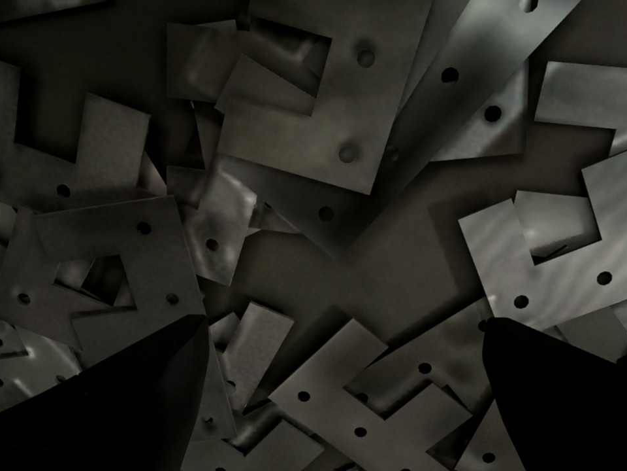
Say the depth of the grey hinge leaf seen at (275, 141).
A) 8 cm
B) 15 cm
C) 4 cm
D) 2 cm
B
Say the depth of the spot at (142, 364).
A) 2 cm
B) 1 cm
C) 8 cm
D) 4 cm
C
Say the depth of the spot at (9, 401).
A) 36 cm
B) 21 cm
C) 62 cm
B
Say the depth of the spot at (278, 466).
A) 35 cm
B) 21 cm
B
Say the depth of the spot at (136, 458).
A) 7 cm
B) 4 cm
A
